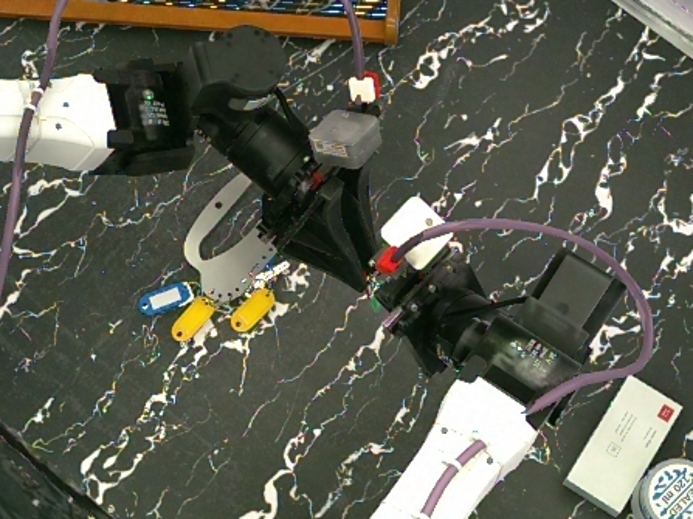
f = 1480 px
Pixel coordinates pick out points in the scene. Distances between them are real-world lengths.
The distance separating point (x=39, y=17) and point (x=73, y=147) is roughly forty centimetres.
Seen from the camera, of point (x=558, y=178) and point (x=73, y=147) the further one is point (x=558, y=178).
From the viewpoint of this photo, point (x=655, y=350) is one hundred thirty-nine centimetres away.
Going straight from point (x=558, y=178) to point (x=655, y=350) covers nineteen centimetres.
